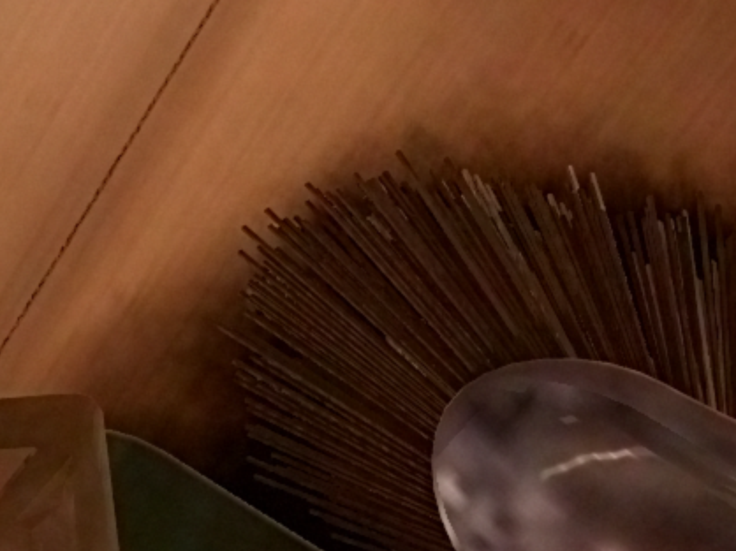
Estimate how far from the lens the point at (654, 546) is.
It's roughly 19.0 cm from the lens.
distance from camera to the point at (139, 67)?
Roughly 22.1 cm.
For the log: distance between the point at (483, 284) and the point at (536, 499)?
Roughly 2.9 cm.
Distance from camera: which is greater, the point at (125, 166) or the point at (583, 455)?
The point at (125, 166), I'd say.
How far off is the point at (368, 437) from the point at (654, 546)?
About 4.3 cm apart.
